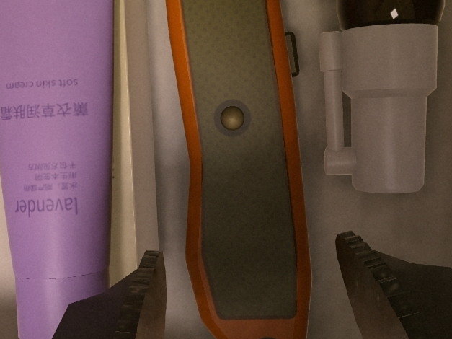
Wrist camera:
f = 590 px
required end effector move to reach the brown spray bottle located at (334, 157) ... Right 2 cm; up 2 cm; forward 2 cm
point (34, 23) left-right offset from the fingertips ... Left 5 cm
Image vertical correction to aim the fingers at the orange utility knife located at (249, 168) ... Up
fingertip-to-point (386, 20) lateral offset ... Right 3 cm
approach-axis distance from the jaw tips to the orange utility knife located at (249, 168) ... 2 cm
remaining fingertip advance to point (34, 23) ... 1 cm
fingertip plane to point (412, 6) ... 1 cm
Up/down to aim the gripper at point (386, 20) (camera frame) ... Up
